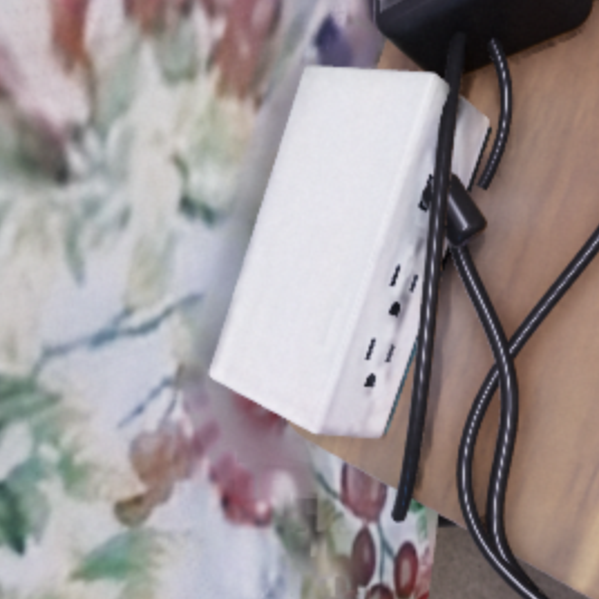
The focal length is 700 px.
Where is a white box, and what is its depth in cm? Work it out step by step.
Position in the image: (358, 150)
Endpoints: (293, 421), (402, 71)
Apparent size = sqrt((402 - 293)^2 + (421 - 71)^2) = 367 px
Physical size: about 13.7 cm
Distance = focal length * physical size / apparent size = 700 * 13.7 / 367 = 26.1 cm
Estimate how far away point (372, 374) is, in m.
0.28
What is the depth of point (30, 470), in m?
0.26
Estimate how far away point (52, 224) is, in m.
0.25
